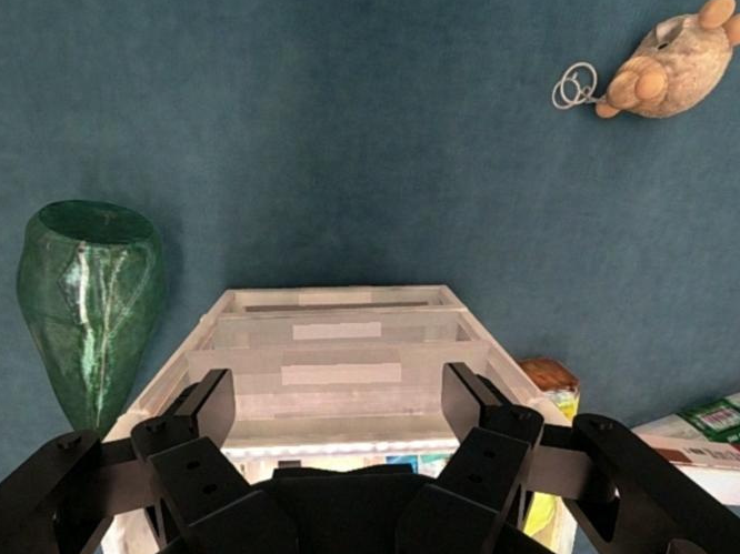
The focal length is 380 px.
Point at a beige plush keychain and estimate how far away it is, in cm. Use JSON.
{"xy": [678, 44], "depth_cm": 25.1}
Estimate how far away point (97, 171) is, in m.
0.313
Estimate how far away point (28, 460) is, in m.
0.085
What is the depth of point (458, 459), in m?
0.076
